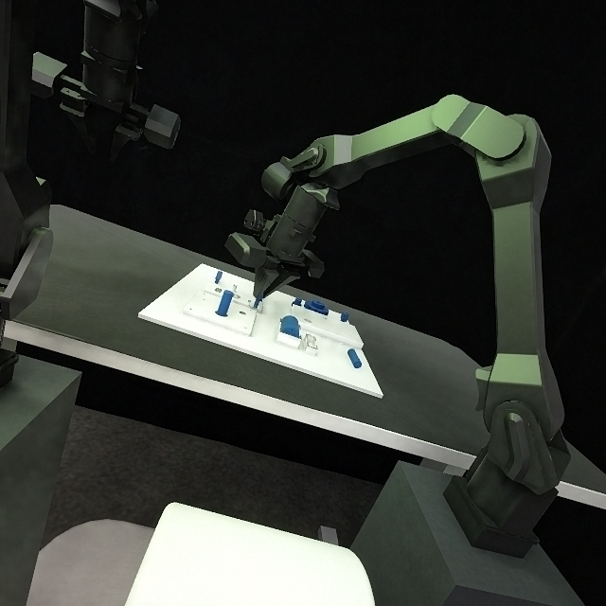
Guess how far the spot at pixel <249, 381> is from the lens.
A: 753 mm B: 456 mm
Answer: B
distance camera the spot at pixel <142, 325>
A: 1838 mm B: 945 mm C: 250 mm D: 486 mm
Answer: D
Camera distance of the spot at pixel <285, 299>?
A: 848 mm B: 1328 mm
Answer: A
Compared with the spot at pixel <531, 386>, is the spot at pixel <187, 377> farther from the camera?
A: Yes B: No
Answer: A
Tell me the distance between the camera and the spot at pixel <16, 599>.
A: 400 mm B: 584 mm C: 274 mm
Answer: A
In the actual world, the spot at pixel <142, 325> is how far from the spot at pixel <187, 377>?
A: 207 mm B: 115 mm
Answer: B
